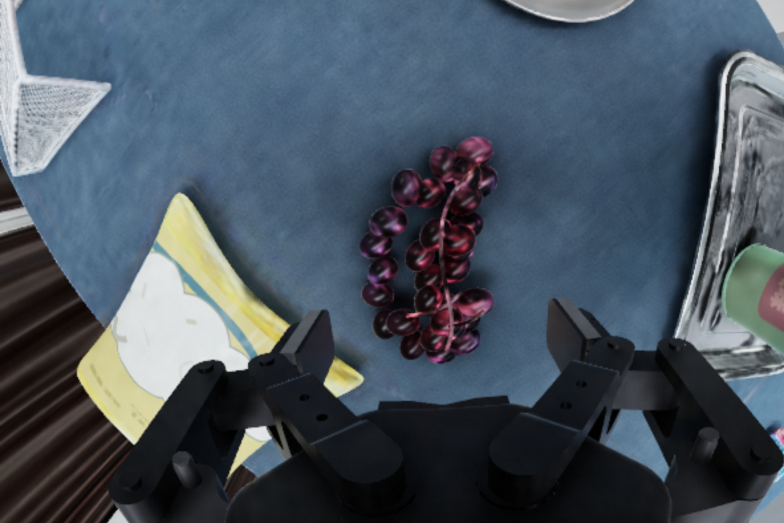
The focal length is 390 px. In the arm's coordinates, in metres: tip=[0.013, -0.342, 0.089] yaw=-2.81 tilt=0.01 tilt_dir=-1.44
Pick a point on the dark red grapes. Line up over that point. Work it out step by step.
Dark red grapes: at (459, 309)
Going straight down, the gripper lands at: (436, 269)
Error right in the picture ≈ 0.012 m
Error up in the picture ≈ -0.024 m
Picture right, in the arm's axes = (cos(yaw), sin(yaw)) = (cos(-2.81), sin(-2.81)) = (-0.946, -0.326)
Picture up, in the arm's axes = (-sin(yaw), cos(yaw)) = (0.326, -0.946)
Move = error right × picture right + error up × picture up = 0.012 × (-0.946, -0.326) + (-0.024) × (0.326, -0.946) = (-0.019, 0.019) m
Target = tip + move = (0.013, -0.342) + (-0.019, 0.019) = (-0.006, -0.323) m
Distance to move = √((-0.019)² + 0.019²) = 0.027 m
Lined up before moving (within 0.02 m)? 0.027 ≥ 0.02, so no
